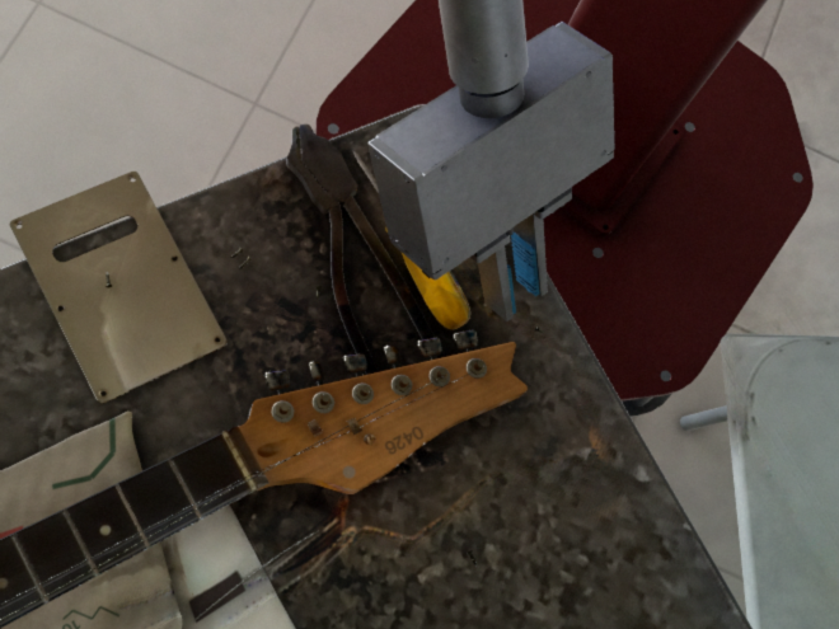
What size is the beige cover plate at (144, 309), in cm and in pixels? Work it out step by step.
Real span ~ 13.9 cm
Opposite edges: (73, 194), (163, 374)
Span in the image = sqrt((163 - 73)**2 + (374 - 194)**2) = 201 px
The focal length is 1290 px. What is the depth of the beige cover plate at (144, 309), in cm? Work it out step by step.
Depth = focal length * real span / span in the image = 1290 * 13.9 / 201 = 89.2 cm
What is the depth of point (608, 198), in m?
1.408
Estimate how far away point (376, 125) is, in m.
0.929
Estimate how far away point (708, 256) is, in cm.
146.2
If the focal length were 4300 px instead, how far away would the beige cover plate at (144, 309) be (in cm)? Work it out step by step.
Depth = focal length * real span / span in the image = 4300 * 13.9 / 201 = 297.4 cm
